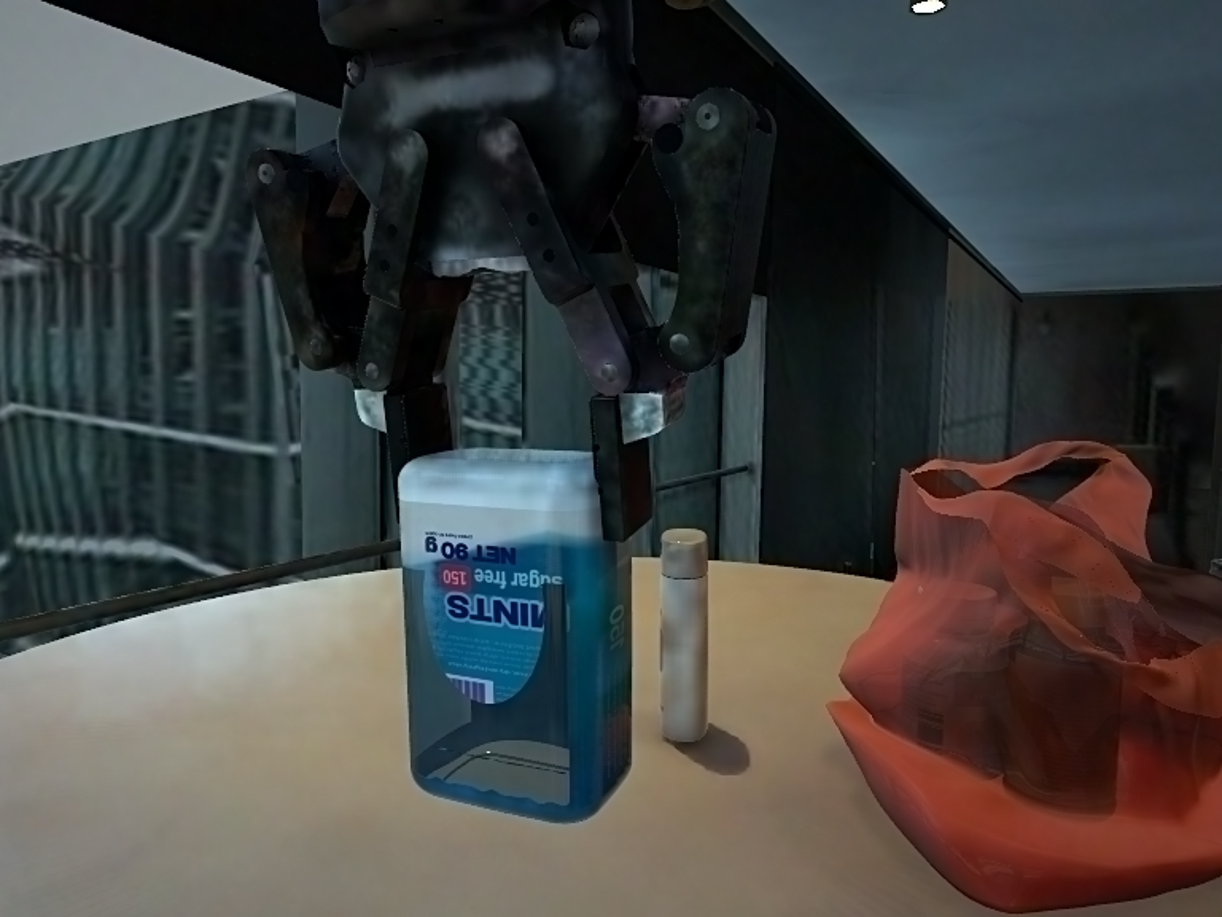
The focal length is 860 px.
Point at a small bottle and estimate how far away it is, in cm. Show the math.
Pixel: (684, 726)
Opposite edges: (683, 578), (683, 741)
Size in the image = 741 - 578 = 163 px
Physical size ≈ 9.6 cm
Distance from the camera = focal length × physical size / size in the image = 860 × 9.6 / 163 = 50.7 cm
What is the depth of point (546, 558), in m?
0.212
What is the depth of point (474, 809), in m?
0.427
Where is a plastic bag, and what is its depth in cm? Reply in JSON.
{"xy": [1101, 749], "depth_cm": 38.6}
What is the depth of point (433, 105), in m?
0.208
